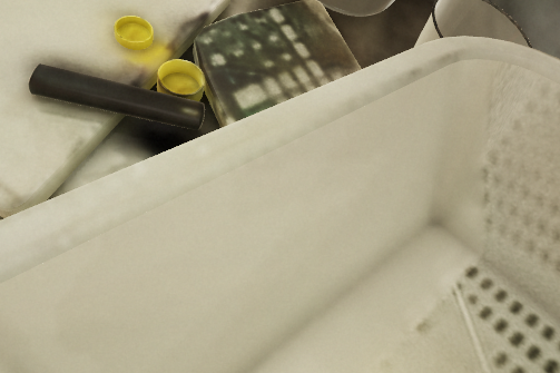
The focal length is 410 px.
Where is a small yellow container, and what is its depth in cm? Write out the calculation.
Position in the image: (140, 31)
Edge pixels: (114, 32), (153, 32)
Size in the image = 153 - 114 = 39 px
True size: about 2.8 cm
Depth = focal length * true size / size in the image = 410 * 2.8 / 39 = 29.4 cm
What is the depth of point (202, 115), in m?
0.290
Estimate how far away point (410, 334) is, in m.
0.271
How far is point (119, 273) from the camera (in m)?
0.158
